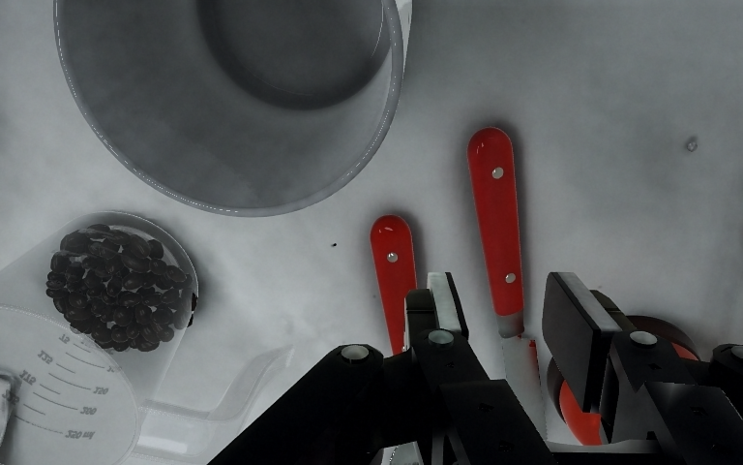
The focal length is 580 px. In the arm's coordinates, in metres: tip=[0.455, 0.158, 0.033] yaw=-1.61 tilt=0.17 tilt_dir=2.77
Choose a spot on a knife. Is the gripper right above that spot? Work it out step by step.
Knife: pixel (490, 161)
Spot straight below the gripper: (474, 195)
Offset right in the image ≈ 0.004 m
Offset up in the image ≈ 0.016 m
Image right, in the arm's axes = (cos(yaw), sin(yaw)) = (cos(-1.61), sin(-1.61)) = (-0.039, -0.999)
Image up, in the arm's axes = (-sin(yaw), cos(yaw)) = (0.999, -0.039)
Move = offset right * image right + offset up * image up = 0.004 * (-0.039, -0.999) + 0.016 * (0.999, -0.039) = (0.016, -0.005) m
New position = tip + move = (0.455, 0.158) + (0.016, -0.005) = (0.471, 0.153) m
Distance to move = sqrt(0.016^2 + (-0.005)^2) = 0.017 m
Lined up (within 0.02 m)? 0.017 < 0.02, so yes
